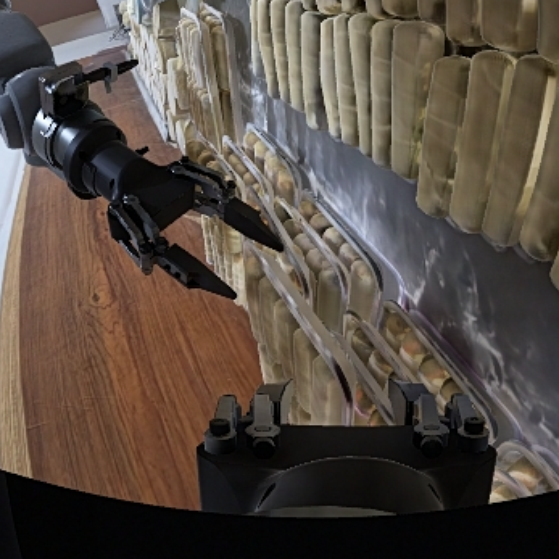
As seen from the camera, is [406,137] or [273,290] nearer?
[406,137]

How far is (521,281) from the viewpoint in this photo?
0.211 meters

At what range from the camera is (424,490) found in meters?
0.085

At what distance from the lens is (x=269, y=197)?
428 mm

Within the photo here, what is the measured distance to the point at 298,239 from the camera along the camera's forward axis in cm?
37.2

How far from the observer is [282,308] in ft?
0.874

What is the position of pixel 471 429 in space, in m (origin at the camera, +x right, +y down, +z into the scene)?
(0.056, 0.046, 0.113)

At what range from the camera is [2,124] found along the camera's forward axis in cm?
35.1

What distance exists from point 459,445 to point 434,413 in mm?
20

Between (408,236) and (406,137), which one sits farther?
(408,236)

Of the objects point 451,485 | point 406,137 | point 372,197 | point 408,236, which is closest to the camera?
point 451,485

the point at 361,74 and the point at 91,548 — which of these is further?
the point at 361,74

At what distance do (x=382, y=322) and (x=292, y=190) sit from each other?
0.566 feet

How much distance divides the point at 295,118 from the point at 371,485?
15.10 inches

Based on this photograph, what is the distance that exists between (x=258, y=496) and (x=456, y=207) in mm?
175

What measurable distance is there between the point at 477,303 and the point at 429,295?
0.052m

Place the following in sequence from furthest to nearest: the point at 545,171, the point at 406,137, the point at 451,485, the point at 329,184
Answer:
the point at 329,184 > the point at 406,137 > the point at 545,171 > the point at 451,485

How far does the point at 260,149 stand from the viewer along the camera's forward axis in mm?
471

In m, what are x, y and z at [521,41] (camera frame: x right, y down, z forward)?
(0.096, -0.094, 0.132)

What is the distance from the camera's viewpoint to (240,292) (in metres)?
0.515

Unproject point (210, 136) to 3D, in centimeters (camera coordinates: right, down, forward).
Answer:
(-9.3, -18.7, 53.7)

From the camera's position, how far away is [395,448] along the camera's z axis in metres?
0.123

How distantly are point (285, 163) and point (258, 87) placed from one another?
0.401 ft
